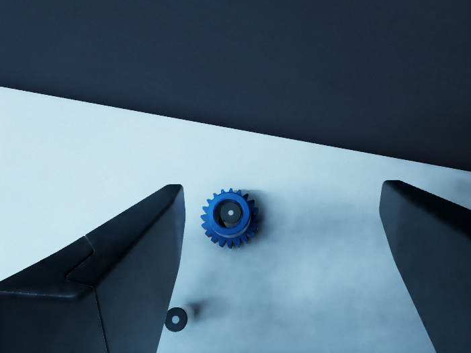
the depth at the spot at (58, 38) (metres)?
Roughly 0.191 meters.
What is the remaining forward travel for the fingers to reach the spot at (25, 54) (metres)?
Roughly 0.100 meters.
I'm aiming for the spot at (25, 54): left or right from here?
Left.
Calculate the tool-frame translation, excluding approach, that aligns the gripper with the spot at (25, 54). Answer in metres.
Left: 0.112 meters; up: 0.023 meters.
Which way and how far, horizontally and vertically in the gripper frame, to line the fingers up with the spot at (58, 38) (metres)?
Left: 0.098 meters; up: 0.030 meters.
